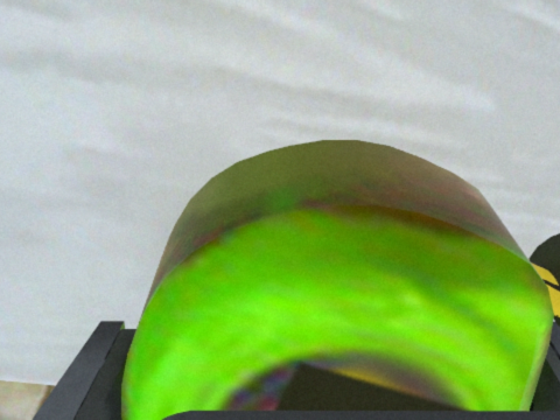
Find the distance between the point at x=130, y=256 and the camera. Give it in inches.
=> Roughly 6.1 in.
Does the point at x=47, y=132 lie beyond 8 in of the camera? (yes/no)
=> no
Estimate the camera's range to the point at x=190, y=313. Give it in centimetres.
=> Its depth is about 8.5 cm.
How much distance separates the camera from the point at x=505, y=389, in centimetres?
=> 9.1 cm.
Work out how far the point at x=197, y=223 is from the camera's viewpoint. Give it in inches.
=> The depth is 3.7 in.
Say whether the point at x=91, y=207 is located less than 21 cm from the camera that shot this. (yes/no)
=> yes
